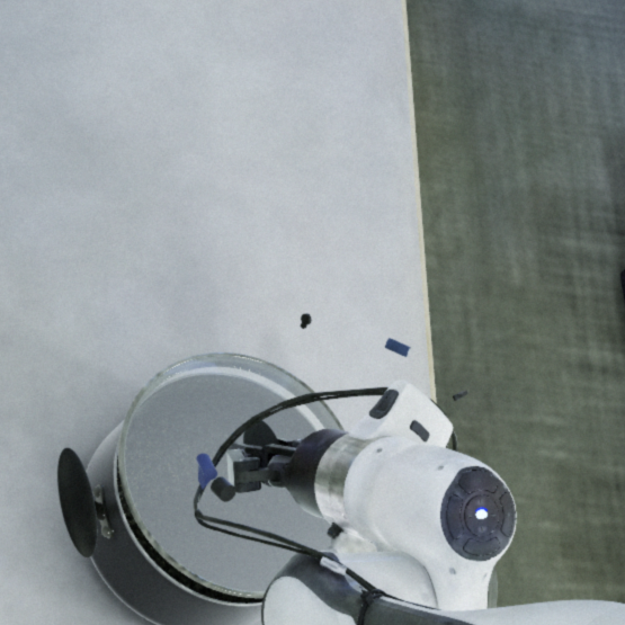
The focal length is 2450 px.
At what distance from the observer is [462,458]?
6.159 ft

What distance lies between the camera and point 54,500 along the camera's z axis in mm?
2257

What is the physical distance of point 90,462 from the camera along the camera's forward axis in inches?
88.82

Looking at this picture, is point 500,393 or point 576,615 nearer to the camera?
point 576,615

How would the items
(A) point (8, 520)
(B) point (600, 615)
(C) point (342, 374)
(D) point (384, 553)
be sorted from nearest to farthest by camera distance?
(B) point (600, 615) → (D) point (384, 553) → (A) point (8, 520) → (C) point (342, 374)

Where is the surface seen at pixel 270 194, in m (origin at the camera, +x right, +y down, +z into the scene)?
(-0.043, -0.121, 2.504)

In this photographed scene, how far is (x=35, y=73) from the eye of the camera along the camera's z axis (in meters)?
2.441

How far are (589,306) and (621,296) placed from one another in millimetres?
56

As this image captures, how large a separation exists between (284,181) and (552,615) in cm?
89.4

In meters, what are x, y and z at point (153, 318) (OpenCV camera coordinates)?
(-0.155, 0.005, 2.383)

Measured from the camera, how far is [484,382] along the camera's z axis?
10.099ft

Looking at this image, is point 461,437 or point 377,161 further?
point 461,437

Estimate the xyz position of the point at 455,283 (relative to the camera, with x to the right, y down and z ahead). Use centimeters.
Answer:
(18.3, -3.7, 312.3)

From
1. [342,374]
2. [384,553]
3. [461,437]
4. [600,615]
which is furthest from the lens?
[461,437]

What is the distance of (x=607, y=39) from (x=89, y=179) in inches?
47.37

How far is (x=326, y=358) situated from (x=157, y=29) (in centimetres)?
38.8

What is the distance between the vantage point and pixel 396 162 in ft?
8.500

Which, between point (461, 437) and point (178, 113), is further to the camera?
point (461, 437)

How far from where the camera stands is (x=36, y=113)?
2.423 metres

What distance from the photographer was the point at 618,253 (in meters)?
3.260

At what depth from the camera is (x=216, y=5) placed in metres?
2.574

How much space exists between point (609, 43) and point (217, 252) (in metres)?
1.134

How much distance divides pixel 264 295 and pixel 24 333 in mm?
264
